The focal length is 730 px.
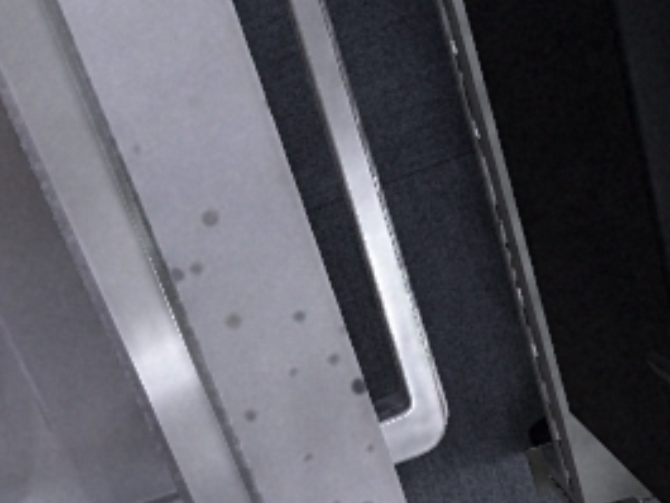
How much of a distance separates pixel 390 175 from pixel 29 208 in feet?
1.761

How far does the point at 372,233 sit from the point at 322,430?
0.128 meters

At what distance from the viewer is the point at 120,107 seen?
0.119 meters

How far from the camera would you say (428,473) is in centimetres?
76.2

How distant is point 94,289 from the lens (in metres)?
0.121

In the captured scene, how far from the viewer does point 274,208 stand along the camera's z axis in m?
0.124

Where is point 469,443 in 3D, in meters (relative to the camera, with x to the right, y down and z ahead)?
(0.136, 0.201, 0.760)

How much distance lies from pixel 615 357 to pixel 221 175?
0.359 m

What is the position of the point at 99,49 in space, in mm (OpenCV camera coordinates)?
(-38, -32, 117)

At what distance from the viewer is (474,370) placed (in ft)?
2.445

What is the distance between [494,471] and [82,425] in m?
0.646

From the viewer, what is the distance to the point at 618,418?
455 millimetres

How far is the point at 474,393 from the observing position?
0.750m

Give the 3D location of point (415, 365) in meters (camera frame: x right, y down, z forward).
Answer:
(0.028, 0.042, 0.264)

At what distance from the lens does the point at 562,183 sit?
0.425 m

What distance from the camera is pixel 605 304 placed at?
418mm
